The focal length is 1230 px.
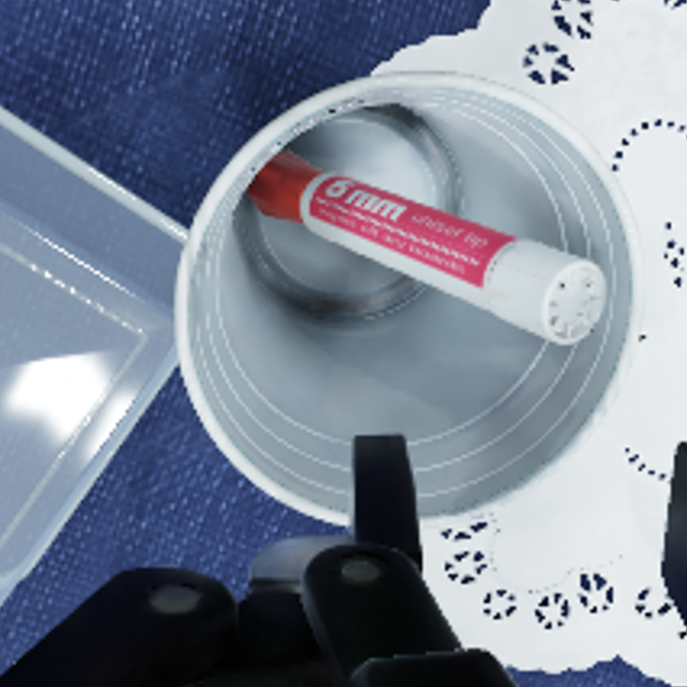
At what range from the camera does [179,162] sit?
354 mm

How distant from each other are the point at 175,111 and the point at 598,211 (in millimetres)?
143

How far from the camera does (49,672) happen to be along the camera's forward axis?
10.6cm

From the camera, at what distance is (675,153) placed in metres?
0.367

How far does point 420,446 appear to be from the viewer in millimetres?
287

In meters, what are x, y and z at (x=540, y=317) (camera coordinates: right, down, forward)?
(0.040, -0.005, 0.254)

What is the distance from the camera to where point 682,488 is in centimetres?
16.6

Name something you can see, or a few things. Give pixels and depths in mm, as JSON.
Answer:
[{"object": "marker", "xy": [556, 295], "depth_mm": 257}]

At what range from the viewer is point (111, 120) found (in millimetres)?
348

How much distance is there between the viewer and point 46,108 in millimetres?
344

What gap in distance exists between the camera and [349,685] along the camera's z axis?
106mm

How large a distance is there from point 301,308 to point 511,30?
0.100 meters

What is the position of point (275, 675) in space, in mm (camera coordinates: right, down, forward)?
(-7, 32, 118)

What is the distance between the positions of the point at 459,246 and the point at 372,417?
0.052m
